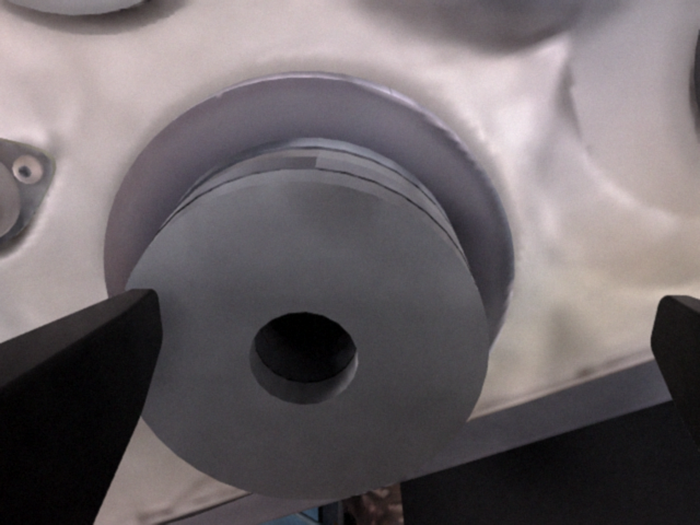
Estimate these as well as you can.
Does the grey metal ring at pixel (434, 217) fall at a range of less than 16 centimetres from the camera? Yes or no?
Yes.

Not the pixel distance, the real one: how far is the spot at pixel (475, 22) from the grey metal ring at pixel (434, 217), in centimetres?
4.8 centimetres.

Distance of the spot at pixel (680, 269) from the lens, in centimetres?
16.5 centimetres.

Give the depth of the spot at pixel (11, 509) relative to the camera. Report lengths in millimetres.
70 millimetres.

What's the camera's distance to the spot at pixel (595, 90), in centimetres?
14.6 centimetres.

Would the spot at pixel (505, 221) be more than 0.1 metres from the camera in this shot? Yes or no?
Yes.

